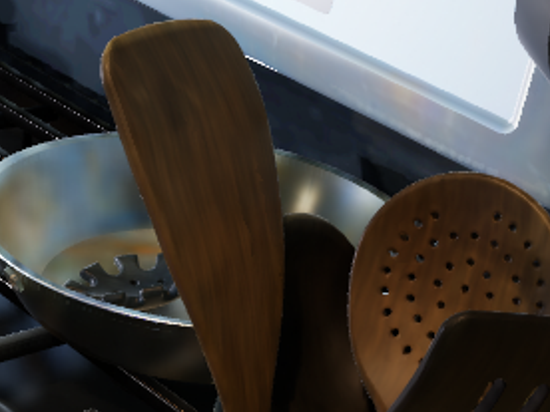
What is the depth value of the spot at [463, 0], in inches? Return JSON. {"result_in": 36.1}
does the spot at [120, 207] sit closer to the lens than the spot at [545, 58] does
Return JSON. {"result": false}
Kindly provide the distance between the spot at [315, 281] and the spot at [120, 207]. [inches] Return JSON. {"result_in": 18.3}
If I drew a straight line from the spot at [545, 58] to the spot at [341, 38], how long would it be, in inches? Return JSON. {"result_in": 19.5}
